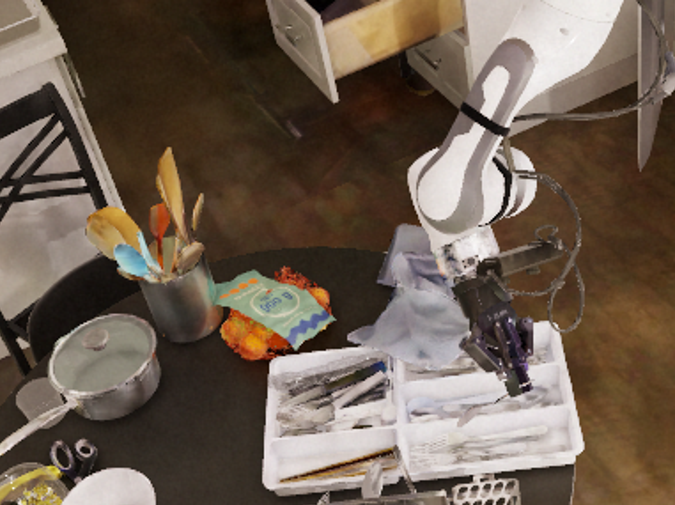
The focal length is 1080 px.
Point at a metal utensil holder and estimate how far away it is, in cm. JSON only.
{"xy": [185, 302], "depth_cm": 200.2}
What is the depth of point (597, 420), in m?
2.65
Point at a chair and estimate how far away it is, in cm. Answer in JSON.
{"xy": [82, 282], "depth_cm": 270.4}
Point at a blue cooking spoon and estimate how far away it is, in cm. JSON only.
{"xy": [137, 266], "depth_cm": 192.5}
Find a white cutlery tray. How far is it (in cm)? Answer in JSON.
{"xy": [298, 458], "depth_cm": 180.5}
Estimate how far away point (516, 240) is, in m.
3.17
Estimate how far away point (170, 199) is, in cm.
191.3
